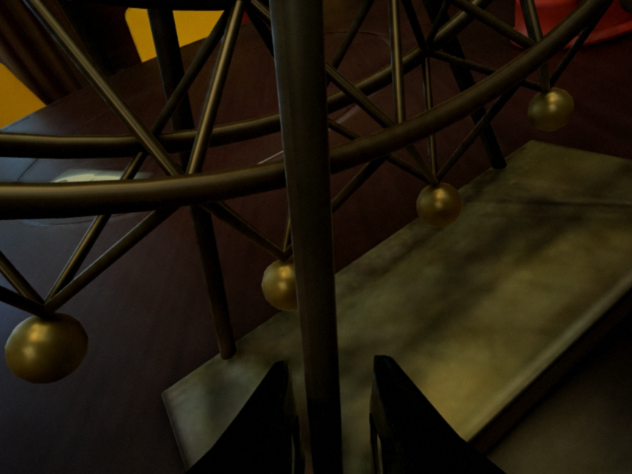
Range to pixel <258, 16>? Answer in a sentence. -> The camera is 3.1 in from pixel <258, 16>.
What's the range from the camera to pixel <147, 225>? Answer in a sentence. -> Pixel <147, 225> sits about 2.8 in away.
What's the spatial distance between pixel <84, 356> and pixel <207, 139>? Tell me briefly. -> Roughly 2.1 in.
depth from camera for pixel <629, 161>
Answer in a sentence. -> I'd estimate 6.9 in.
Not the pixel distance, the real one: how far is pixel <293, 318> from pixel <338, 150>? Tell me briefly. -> 4.0 in
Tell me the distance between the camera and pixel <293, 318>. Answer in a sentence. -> It's roughly 6.6 in from the lens.
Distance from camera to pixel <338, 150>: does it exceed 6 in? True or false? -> False.
